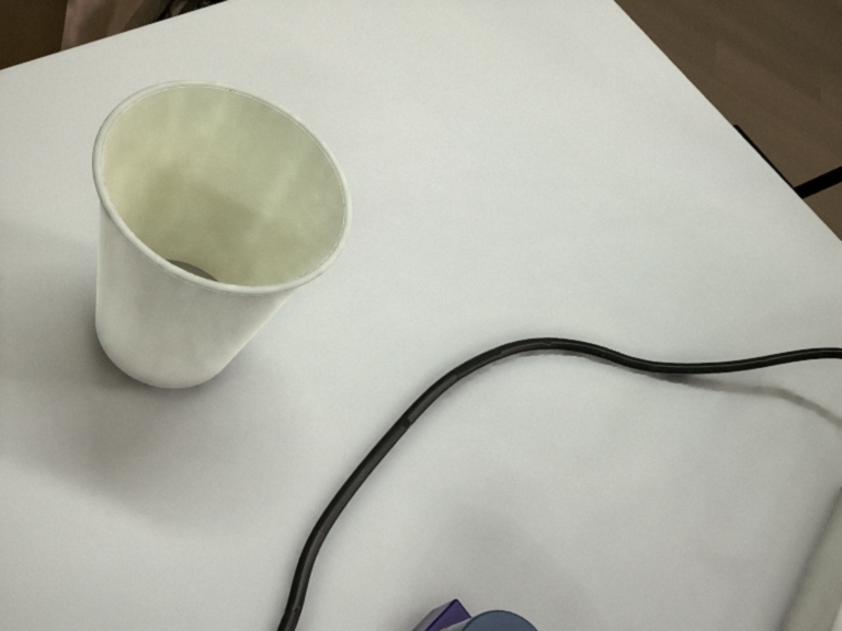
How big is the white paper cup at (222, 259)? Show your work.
Real size ≈ 11.0 cm
Opposite edges: (219, 82), (225, 365)
Size in pixels = √((225 − 219)² + (365 − 82)²) = 283 px
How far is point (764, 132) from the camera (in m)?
2.134
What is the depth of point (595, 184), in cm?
56.0
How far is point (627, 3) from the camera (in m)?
2.150
